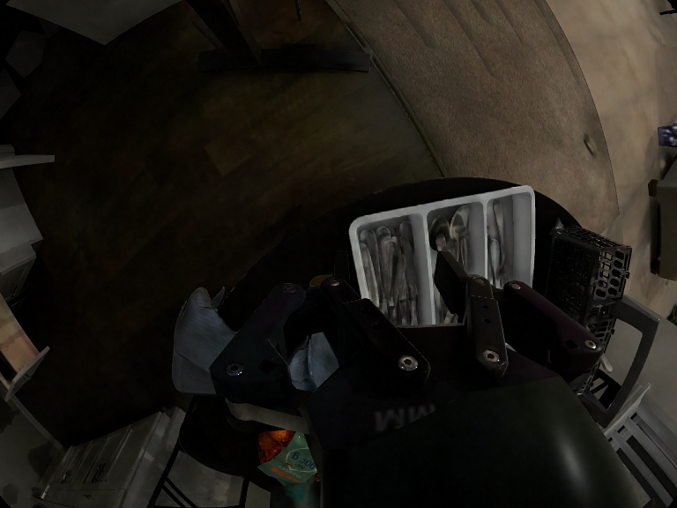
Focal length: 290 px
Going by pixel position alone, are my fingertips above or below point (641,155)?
Below
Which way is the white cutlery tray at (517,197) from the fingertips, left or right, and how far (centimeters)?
25 cm right
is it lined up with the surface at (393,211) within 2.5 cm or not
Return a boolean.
False
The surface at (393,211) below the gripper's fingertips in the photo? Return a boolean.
False
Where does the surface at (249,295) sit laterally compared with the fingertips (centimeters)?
17 cm left
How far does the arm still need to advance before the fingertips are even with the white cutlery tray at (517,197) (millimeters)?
~236 mm
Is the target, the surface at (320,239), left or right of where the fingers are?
Left
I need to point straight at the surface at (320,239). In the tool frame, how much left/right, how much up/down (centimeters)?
6 cm left, then 7 cm down
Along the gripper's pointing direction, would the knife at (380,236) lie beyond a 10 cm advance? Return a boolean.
True
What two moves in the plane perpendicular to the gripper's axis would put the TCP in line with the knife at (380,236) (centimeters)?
3 cm right, then 6 cm down
